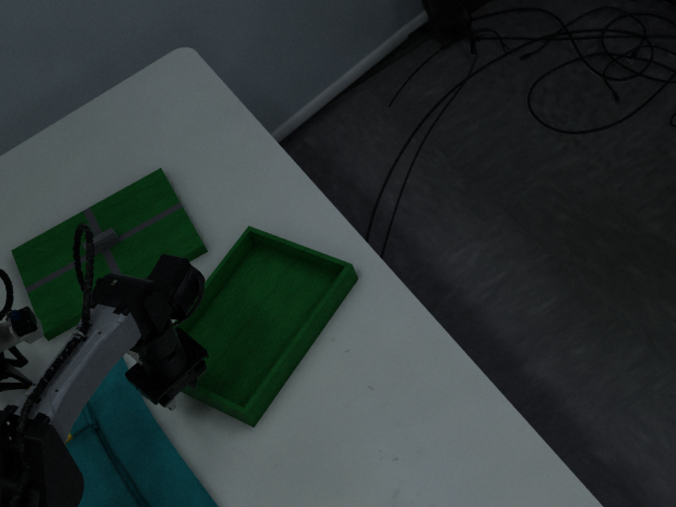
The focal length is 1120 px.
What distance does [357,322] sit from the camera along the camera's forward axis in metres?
1.675

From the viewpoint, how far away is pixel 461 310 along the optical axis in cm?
258.5

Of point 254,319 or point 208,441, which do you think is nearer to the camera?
point 208,441

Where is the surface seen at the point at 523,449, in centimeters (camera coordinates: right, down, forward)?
(24.3, 25.7, 147.8)

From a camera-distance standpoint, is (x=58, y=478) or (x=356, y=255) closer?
(x=58, y=478)

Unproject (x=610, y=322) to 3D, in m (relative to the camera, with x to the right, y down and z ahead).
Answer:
(0.594, 0.151, 2.462)

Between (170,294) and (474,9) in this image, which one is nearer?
(170,294)

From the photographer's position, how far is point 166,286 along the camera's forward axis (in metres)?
1.440

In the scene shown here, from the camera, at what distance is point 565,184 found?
273.3cm

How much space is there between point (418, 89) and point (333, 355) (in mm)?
1559

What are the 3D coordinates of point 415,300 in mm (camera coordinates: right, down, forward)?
(115, 70, 1672)

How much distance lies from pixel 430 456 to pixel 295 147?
1670 mm

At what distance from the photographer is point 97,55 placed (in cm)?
251.7

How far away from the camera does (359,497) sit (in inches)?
58.94

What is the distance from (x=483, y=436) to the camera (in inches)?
59.23

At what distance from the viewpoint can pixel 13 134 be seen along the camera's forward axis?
2.488 m

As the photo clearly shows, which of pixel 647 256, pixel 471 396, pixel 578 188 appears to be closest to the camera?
pixel 471 396

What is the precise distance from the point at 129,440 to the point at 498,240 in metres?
1.283

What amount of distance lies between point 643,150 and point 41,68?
4.685ft

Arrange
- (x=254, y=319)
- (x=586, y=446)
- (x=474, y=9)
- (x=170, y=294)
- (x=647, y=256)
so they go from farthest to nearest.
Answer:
(x=474, y=9)
(x=647, y=256)
(x=586, y=446)
(x=254, y=319)
(x=170, y=294)

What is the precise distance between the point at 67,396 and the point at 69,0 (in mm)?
1359

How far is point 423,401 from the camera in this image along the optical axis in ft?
5.124

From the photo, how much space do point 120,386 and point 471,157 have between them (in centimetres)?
141.4
